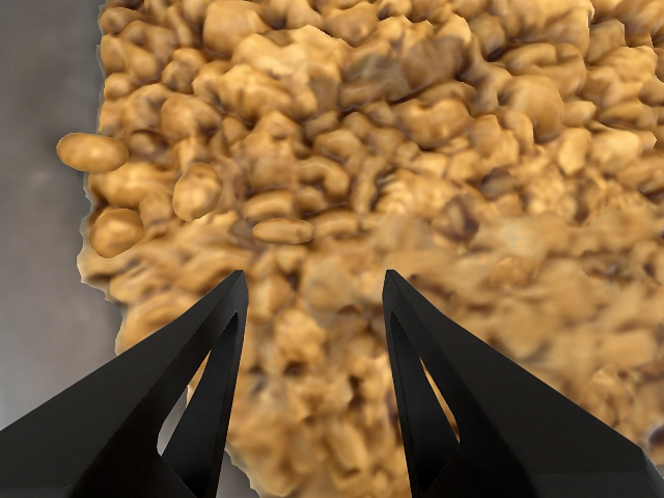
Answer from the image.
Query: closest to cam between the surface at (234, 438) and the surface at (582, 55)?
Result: The surface at (234, 438).
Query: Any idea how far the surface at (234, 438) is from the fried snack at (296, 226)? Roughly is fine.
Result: 0.11 metres.
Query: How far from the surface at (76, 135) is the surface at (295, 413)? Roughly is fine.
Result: 0.19 metres.
